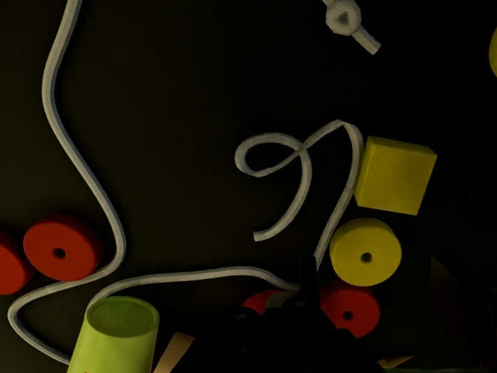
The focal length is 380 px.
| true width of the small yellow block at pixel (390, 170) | 2.9 cm. |
